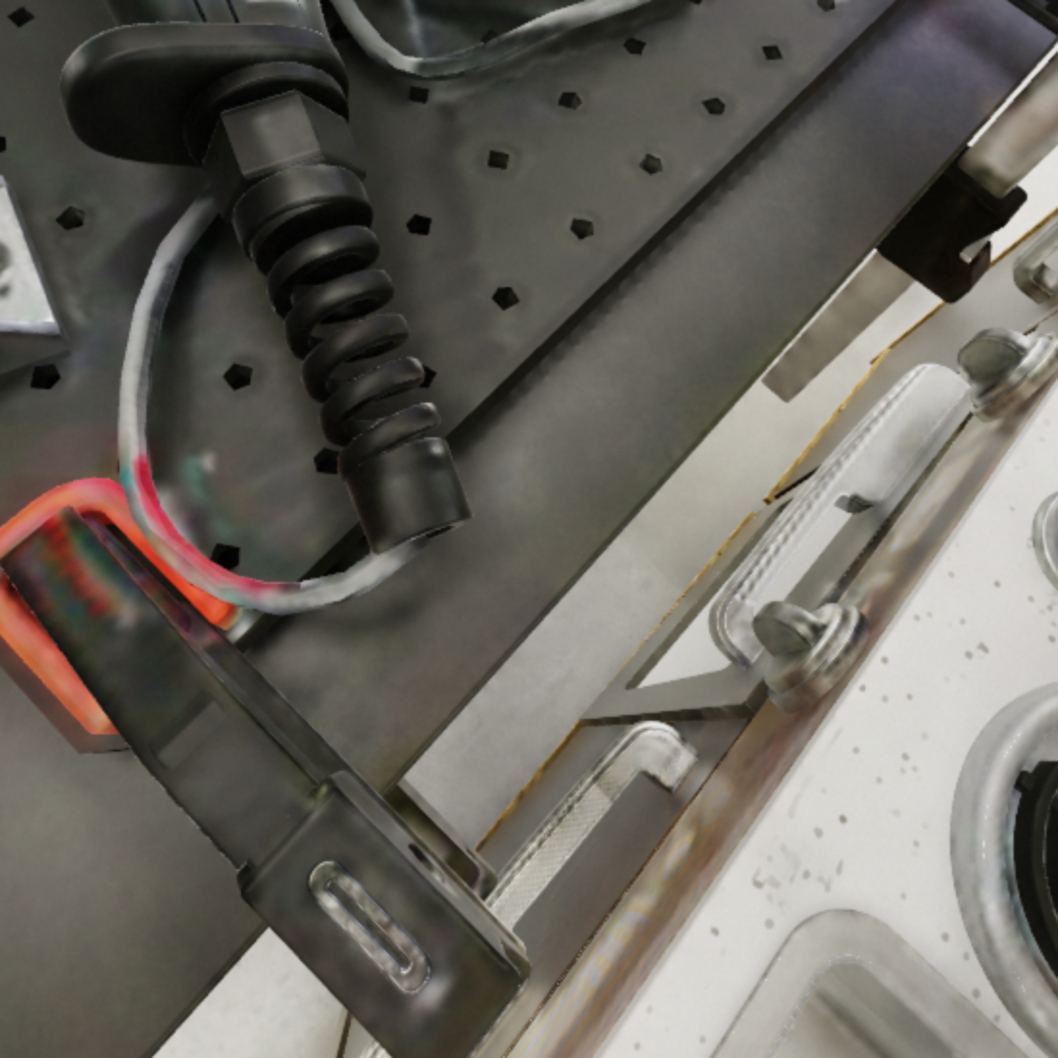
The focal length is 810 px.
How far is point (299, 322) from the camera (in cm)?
13.5
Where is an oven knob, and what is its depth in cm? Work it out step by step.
Location: (791, 629)
Edge pixels: (764, 605), (821, 662)
Apparent span = √((821 − 764)² + (662 − 605)²) = 81 px
Actual span ≈ 3.5 cm
Depth = focal length × actual span / apparent span = 810 × 3.5 / 81 = 35.0 cm
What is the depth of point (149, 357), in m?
0.149
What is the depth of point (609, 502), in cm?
17.2
